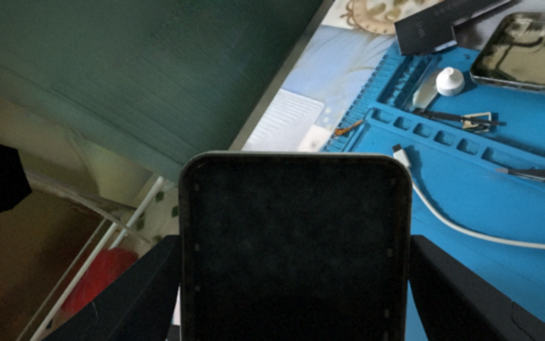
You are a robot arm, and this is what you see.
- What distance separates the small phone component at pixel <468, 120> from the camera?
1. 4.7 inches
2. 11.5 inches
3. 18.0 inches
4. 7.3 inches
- 2
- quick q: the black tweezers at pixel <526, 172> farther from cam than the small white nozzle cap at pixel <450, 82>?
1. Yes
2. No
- 2
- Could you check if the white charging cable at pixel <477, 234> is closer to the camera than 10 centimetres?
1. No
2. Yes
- 1
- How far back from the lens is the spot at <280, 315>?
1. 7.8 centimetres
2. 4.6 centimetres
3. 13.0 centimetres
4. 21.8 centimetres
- 3
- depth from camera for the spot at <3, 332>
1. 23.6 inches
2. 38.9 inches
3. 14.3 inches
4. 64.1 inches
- 4
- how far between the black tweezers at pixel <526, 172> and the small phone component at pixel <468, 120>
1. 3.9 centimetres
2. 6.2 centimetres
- 2
